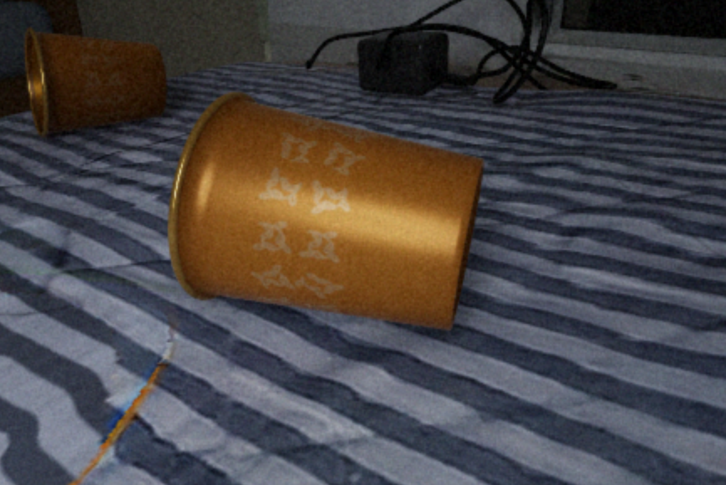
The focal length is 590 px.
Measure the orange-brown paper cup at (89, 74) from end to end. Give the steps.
Real span: about 10.2 cm
Edges: (26, 83), (164, 64)
Apparent span = sqrt((164 - 26)^2 + (83 - 64)^2) = 139 px
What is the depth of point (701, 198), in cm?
25.3
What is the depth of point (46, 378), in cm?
17.6
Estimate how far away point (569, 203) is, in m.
0.259
